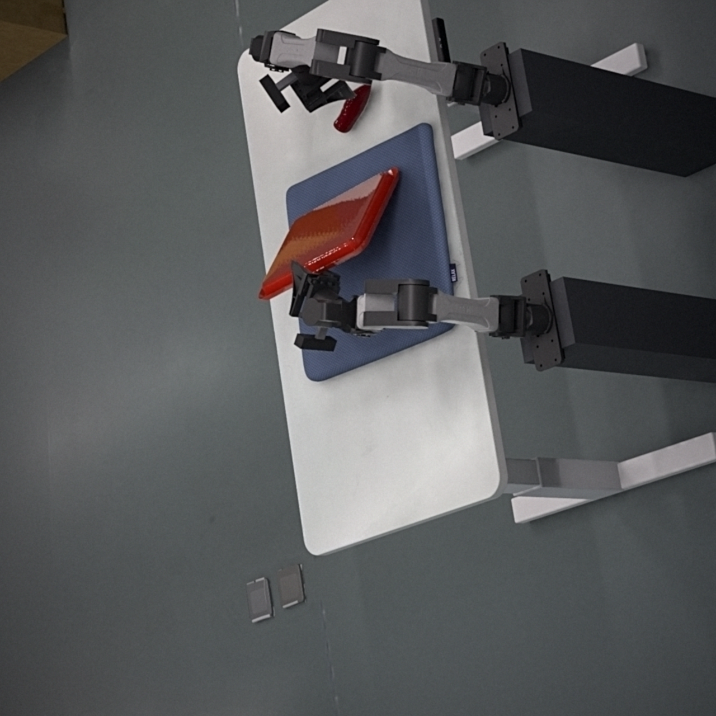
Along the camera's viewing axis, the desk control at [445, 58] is 453 centimetres out.
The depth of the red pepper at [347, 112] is 464 centimetres.
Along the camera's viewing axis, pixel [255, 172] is 491 centimetres out.
